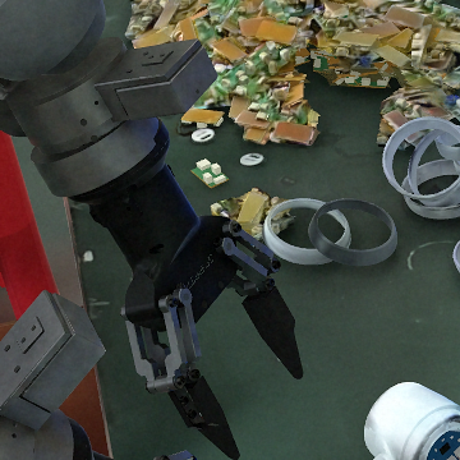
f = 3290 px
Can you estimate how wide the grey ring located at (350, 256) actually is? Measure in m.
I'd estimate 0.06 m.
